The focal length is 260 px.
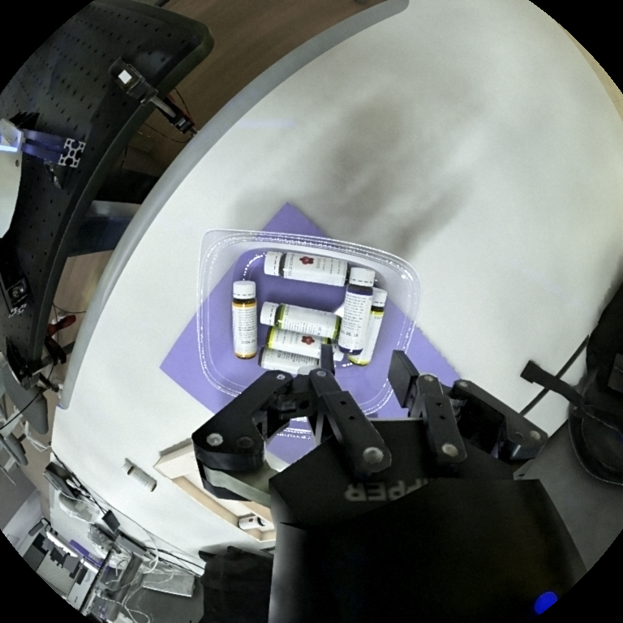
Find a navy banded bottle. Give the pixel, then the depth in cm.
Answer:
(358, 312), 22.3 cm

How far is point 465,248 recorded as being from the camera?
0.800ft

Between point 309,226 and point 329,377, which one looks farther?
point 309,226

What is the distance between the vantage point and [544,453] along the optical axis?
325 millimetres

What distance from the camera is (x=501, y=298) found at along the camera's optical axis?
0.844ft

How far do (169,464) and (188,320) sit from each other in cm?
25.1

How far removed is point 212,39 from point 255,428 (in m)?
0.369

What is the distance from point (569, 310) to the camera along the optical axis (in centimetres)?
25.6

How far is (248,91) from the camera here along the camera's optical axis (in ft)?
0.677

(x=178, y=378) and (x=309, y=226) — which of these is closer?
(x=309, y=226)

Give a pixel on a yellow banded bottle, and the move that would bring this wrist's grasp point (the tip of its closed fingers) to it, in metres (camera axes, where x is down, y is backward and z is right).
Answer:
(311, 342), offset (-0.002, -0.083, -0.032)

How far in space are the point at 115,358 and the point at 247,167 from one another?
313 mm

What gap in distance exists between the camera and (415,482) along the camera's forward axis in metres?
0.061

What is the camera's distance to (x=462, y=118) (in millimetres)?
199

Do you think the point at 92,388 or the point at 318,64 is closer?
the point at 318,64

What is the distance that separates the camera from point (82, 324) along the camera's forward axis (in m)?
0.299

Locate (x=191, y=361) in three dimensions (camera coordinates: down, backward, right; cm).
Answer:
(6.0, -29.1, -14.5)

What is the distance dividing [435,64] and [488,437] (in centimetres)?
35.8

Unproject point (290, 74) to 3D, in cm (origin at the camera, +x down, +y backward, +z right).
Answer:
(-25.0, -19.6, -2.2)
